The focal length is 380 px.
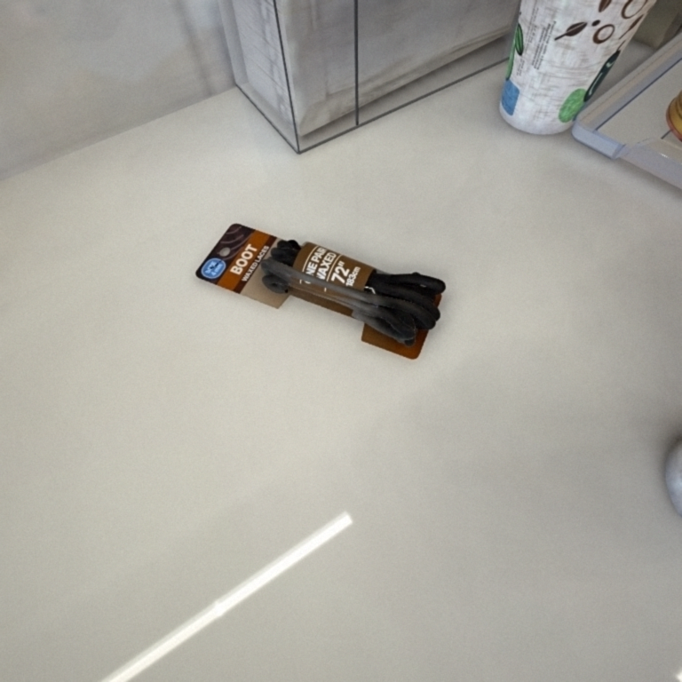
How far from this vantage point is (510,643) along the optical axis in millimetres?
154

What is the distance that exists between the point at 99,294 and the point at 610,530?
1.001 feet

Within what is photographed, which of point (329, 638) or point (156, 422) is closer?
point (329, 638)

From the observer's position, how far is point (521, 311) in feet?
0.728

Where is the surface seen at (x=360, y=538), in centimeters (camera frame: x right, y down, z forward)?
(0.9, 9.0, 17.3)

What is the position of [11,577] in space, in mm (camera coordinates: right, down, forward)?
(-150, 108, 172)

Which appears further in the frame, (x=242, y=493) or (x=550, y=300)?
(x=550, y=300)

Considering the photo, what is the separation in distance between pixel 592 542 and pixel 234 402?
0.597 feet

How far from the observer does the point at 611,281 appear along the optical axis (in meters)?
0.228

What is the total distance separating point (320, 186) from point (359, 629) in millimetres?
260

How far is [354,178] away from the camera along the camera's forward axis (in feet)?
0.906

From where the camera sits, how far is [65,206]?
0.906 feet

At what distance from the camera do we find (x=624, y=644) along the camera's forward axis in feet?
0.501

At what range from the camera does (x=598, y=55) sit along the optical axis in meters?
0.234

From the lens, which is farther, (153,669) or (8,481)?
(8,481)

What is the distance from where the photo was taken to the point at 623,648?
0.152m

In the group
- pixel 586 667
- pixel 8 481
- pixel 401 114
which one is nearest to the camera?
pixel 586 667

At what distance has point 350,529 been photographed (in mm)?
175

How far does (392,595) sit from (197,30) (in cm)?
38.8

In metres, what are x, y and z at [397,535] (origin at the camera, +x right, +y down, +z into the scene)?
(0.026, 0.089, 0.173)

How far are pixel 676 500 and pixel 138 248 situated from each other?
330mm

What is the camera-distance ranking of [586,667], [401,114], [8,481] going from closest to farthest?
[586,667], [8,481], [401,114]

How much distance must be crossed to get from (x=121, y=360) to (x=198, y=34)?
0.255 metres
